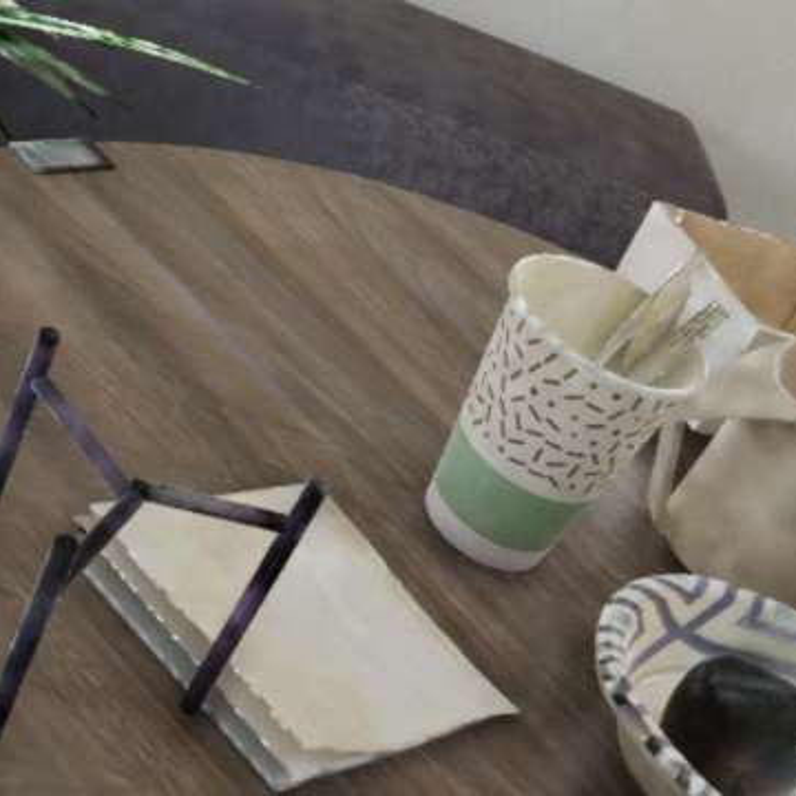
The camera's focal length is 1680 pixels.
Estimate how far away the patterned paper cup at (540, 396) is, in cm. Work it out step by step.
True size ≈ 13.1 cm
Edges: (429, 514), (644, 289)
Apparent size = sqrt((644 - 429)^2 + (514 - 289)^2) = 311 px
Depth = focal length * true size / apparent size = 1680 * 13.1 / 311 = 70.8 cm
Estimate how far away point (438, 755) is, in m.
0.611
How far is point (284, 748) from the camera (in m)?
0.564
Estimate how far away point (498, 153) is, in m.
1.866
